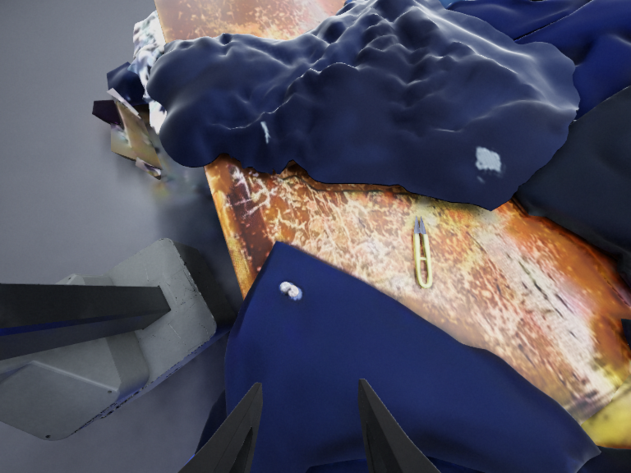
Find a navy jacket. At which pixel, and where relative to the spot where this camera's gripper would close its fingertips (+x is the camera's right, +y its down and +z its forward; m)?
(412,122), offset (0.139, -0.238, 0.168)

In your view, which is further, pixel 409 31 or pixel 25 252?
pixel 25 252

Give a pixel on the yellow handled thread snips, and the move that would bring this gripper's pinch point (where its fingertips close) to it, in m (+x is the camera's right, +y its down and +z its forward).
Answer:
(426, 241), offset (0.164, -0.069, 0.177)

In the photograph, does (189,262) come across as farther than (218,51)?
Yes

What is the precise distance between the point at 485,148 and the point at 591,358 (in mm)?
298

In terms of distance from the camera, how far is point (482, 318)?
245mm

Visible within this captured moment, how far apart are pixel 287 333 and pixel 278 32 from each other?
2.009ft

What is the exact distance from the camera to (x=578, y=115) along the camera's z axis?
301 mm

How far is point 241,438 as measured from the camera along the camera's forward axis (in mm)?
67

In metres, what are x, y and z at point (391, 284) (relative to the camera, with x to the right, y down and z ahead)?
(0.107, 0.068, 0.258)

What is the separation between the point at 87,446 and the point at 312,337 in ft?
4.640

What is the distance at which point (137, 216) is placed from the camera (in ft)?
3.659

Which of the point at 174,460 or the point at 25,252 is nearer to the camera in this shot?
the point at 174,460

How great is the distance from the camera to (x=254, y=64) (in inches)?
11.91

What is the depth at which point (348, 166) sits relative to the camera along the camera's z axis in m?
0.268

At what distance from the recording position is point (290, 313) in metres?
0.226

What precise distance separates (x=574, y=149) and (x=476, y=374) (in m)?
0.340

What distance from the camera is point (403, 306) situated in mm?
239

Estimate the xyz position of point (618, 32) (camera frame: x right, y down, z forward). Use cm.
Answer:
(45.8, -30.9, 27.7)
